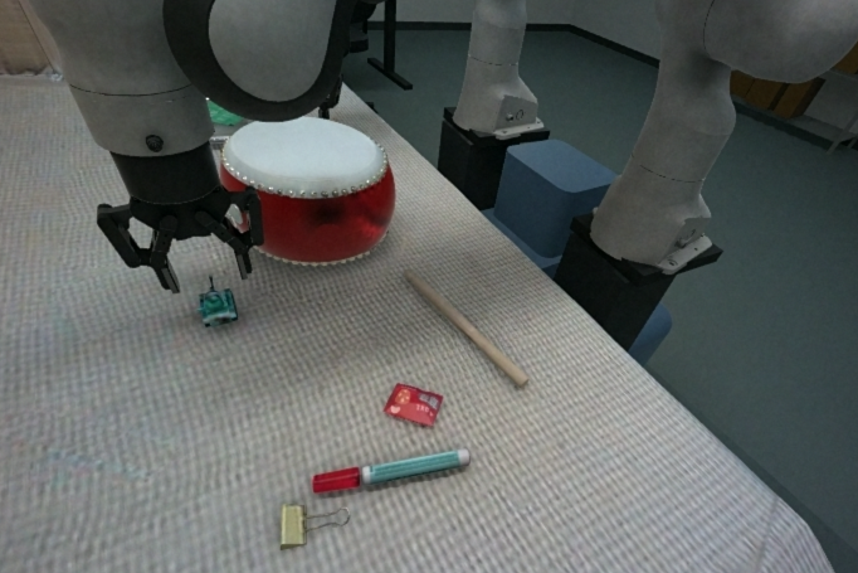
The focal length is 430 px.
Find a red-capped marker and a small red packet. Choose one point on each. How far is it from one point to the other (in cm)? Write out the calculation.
Red-capped marker: pixel (388, 470), depth: about 39.1 cm
Small red packet: pixel (417, 412), depth: about 44.9 cm
Gap in the image plane: about 4.4 cm
Depth gap = 44.9 - 39.1 = 5.8 cm
Total distance = sqrt(gap in the image plane^2 + depth gap^2) = sqrt(4.4^2 + 5.8^2) = 7.3 cm
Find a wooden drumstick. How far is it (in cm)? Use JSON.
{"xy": [427, 292], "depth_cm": 57.5}
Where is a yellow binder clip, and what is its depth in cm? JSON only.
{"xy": [293, 538], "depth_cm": 35.0}
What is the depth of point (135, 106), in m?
0.312
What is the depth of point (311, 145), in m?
0.579
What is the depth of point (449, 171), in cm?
108.3
